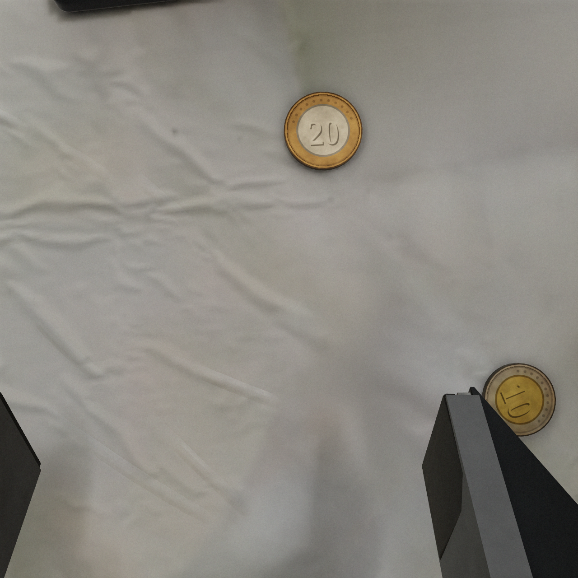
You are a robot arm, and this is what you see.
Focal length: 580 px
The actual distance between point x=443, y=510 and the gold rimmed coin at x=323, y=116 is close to 154 millimeters.
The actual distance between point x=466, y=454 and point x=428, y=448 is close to 22 millimeters.
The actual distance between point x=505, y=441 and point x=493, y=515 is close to 14 millimeters.
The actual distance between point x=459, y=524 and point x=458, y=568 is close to 8 millimeters.
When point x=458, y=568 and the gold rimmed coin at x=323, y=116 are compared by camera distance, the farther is the gold rimmed coin at x=323, y=116.
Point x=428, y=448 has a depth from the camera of 117 millimeters.
